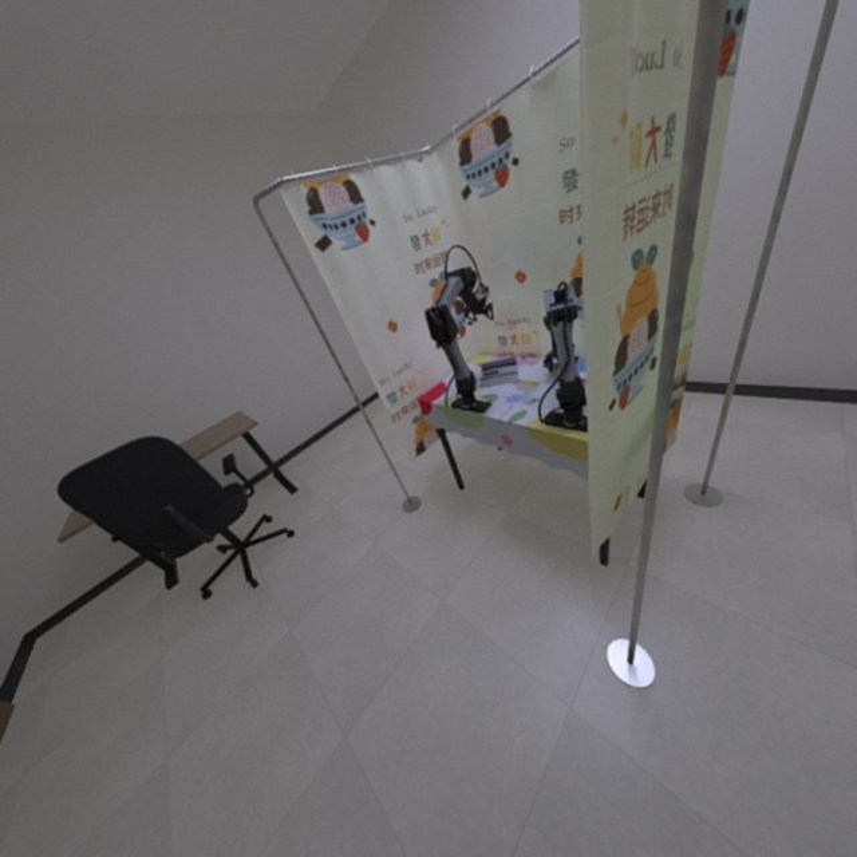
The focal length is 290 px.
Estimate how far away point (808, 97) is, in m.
0.681
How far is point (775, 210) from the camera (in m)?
0.800
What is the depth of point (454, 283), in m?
1.114
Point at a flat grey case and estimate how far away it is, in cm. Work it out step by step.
Location: (496, 374)
Endpoints: (480, 375), (516, 368)
Size in the image = √((516 − 480)² + (375 − 368)²) = 37 px
Actual size ≈ 18.7 cm
Depth = focal length × actual size / size in the image = 290 × 18.7 / 37 = 146.6 cm
